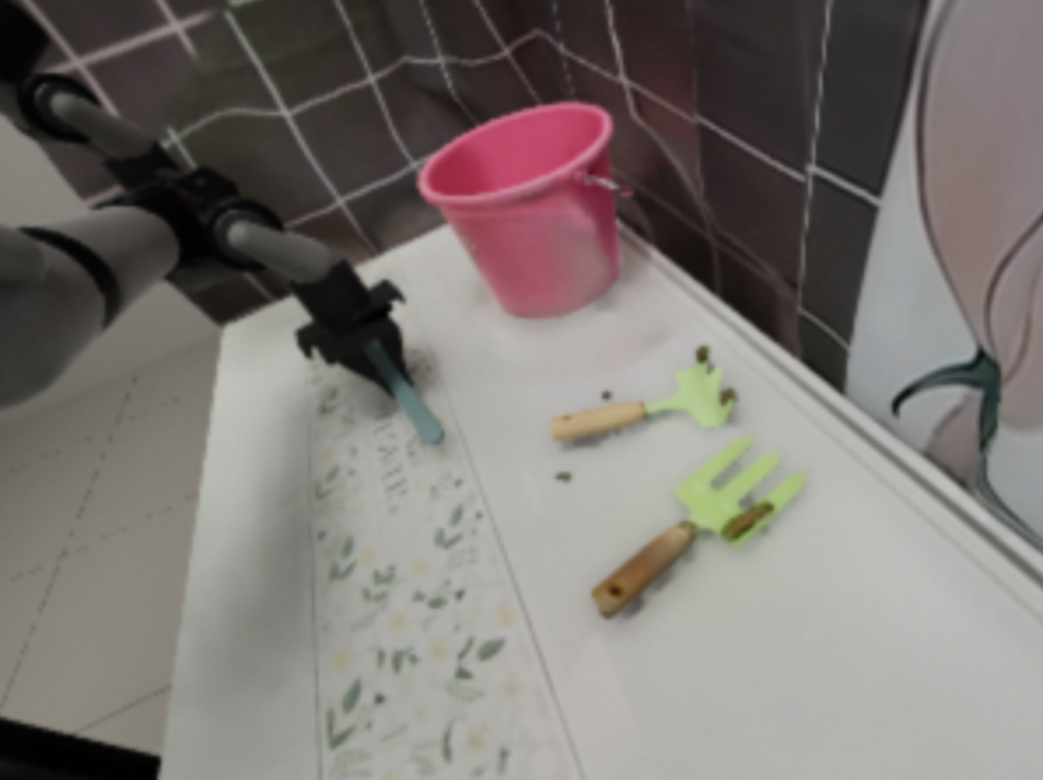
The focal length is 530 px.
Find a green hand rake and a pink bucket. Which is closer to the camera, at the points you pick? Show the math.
Green hand rake: at (708, 386), depth ≈ 46.0 cm
Pink bucket: at (537, 264), depth ≈ 53.7 cm
Depths: 46.0 < 53.7
Closer to the camera: green hand rake
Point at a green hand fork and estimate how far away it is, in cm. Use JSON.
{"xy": [624, 589], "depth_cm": 34.2}
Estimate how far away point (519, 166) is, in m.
0.64
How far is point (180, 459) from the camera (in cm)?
178.1
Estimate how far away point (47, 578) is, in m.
1.55
